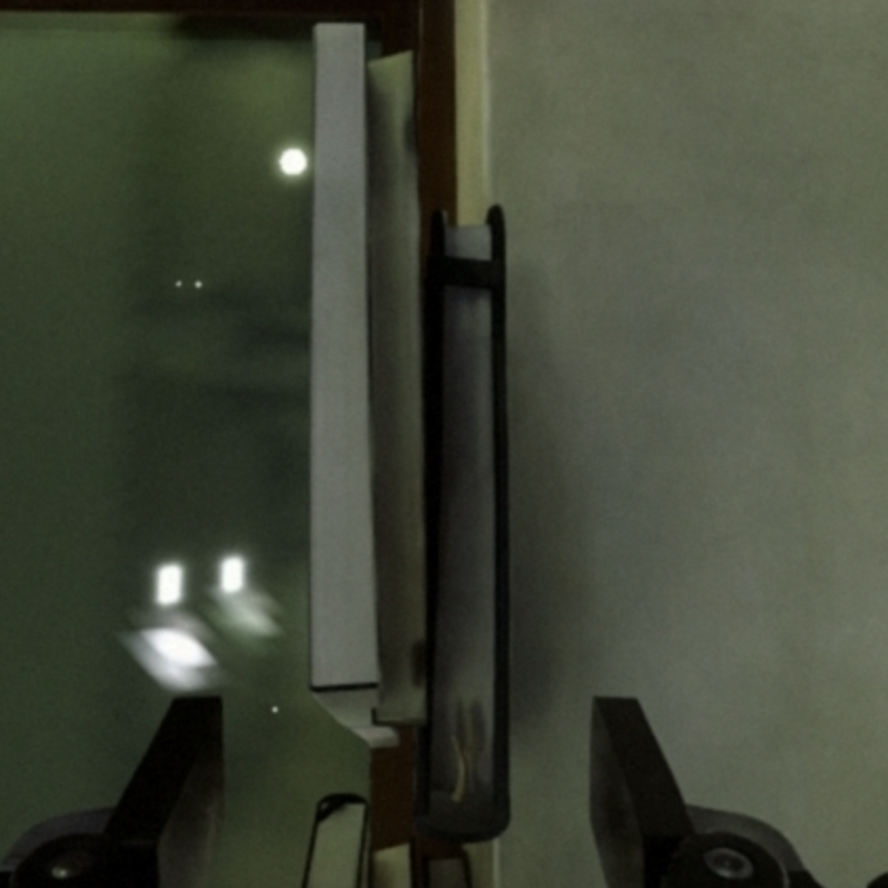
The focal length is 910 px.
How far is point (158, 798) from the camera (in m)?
0.115
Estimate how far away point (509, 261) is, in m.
0.281
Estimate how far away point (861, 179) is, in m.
0.286
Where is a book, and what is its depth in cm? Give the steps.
Location: (334, 124)
Edges: (321, 23), (355, 732)
Size in the image = √((355 − 321)² + (732 − 23)²) = 710 px
Actual size ≈ 13.5 cm
Depth = focal length × actual size ÷ size in the image = 910 × 13.5 ÷ 710 = 17.3 cm
